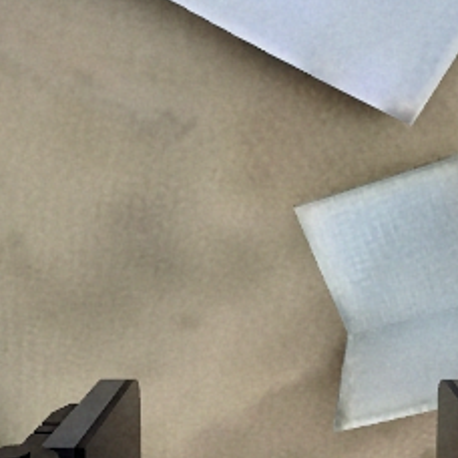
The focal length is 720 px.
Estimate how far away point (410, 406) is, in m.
0.174
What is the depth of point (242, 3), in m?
0.138
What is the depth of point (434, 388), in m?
0.174
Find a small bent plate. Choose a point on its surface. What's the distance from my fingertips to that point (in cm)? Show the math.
Where the fingertips would meet: at (289, 432), depth ≈ 14.0 cm
Small bent plate: at (434, 298), depth ≈ 18.0 cm
Ahead = object depth − fingertip depth = 18.0 − 14.0 = 4.0 cm
Right of the fingertips ≈ 3.7 cm
Down from the fingertips ≈ -2.2 cm
Distance = √(ahead² + right² + down²) = √(4.0² + 3.7² + (-2.2)²) = 5.9 cm
